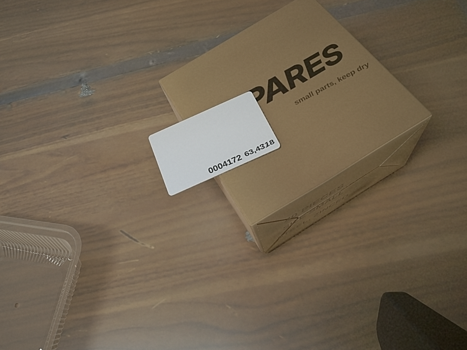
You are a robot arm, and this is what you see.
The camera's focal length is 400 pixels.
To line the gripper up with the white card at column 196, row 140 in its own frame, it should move 0.5 centimeters left and 2.9 centimeters down.
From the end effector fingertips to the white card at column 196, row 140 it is 22.2 centimeters.
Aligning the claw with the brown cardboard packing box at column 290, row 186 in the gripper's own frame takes 6.0 centimeters right and 5.2 centimeters down.
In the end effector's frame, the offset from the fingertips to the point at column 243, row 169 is 2.9 centimeters right, 4.4 centimeters down and 20.0 centimeters forward.
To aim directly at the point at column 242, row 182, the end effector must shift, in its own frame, down.
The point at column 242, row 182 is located 20.1 centimeters from the end effector's fingertips.
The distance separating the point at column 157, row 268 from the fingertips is 28.1 centimeters.
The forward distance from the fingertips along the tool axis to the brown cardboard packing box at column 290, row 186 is 18.6 centimeters.
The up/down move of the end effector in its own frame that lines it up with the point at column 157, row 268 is 15.1 centimeters down.
